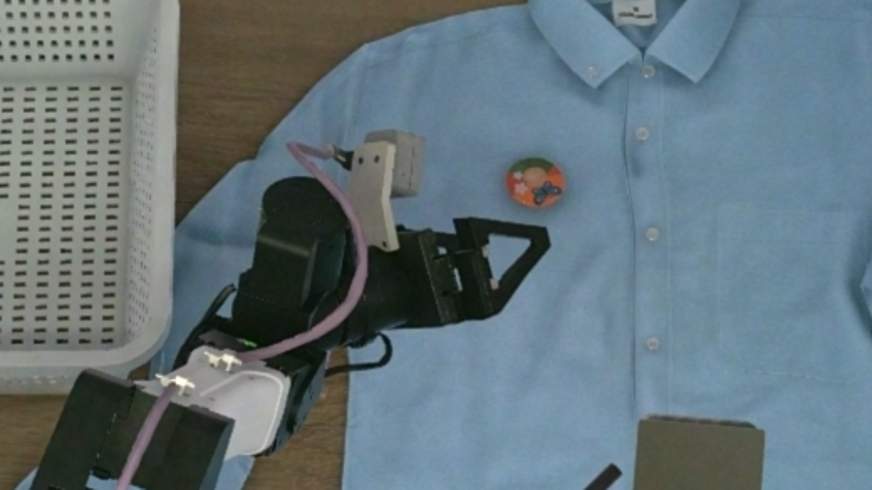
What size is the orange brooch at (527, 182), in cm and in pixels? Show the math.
True size ≈ 4.4 cm
Opposite edges: (506, 182), (565, 182)
Size in the image = 565 − 506 = 59 px
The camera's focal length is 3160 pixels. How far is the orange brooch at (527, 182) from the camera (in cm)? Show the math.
Depth = focal length × true size / size in the image = 3160 × 4.4 / 59 = 235.7 cm
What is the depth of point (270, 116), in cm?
238.0
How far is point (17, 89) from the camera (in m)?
2.39
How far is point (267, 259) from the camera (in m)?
1.97
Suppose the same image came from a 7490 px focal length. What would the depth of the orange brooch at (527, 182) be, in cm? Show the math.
Depth = focal length × true size / size in the image = 7490 × 4.4 / 59 = 558.6 cm
